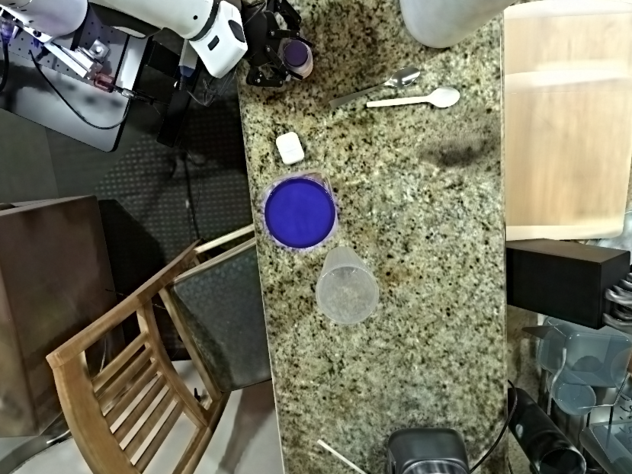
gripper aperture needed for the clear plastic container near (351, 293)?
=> about 100mm
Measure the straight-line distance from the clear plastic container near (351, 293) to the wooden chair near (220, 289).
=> about 555mm
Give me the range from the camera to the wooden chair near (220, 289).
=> about 1233mm
